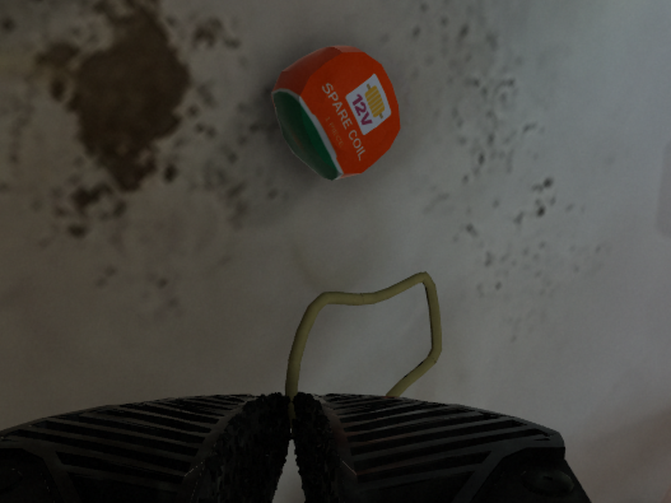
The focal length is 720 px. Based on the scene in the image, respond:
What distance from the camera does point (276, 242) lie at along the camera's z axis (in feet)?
0.746

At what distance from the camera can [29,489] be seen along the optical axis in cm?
7.0

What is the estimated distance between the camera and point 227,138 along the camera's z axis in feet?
0.694

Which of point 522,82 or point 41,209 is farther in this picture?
point 522,82

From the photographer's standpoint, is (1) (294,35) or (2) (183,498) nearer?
(2) (183,498)

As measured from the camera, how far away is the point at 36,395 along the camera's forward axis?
0.663 feet

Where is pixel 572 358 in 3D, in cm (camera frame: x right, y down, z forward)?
(10.1, 4.6, 30.7)

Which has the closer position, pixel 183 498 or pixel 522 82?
pixel 183 498

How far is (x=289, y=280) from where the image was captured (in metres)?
0.233

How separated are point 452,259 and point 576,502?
19.6cm

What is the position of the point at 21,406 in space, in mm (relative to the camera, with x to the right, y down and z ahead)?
(-89, 44, 201)

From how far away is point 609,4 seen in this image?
26.9 centimetres

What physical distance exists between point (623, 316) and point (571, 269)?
4.3 centimetres

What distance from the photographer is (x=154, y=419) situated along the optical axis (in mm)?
88

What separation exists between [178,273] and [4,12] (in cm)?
8.2

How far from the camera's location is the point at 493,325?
0.281 m

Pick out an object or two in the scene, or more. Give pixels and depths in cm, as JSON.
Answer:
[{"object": "orange package", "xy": [332, 133], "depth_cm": 19.7}, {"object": "thin yellow strand", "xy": [303, 335], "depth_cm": 11.8}]
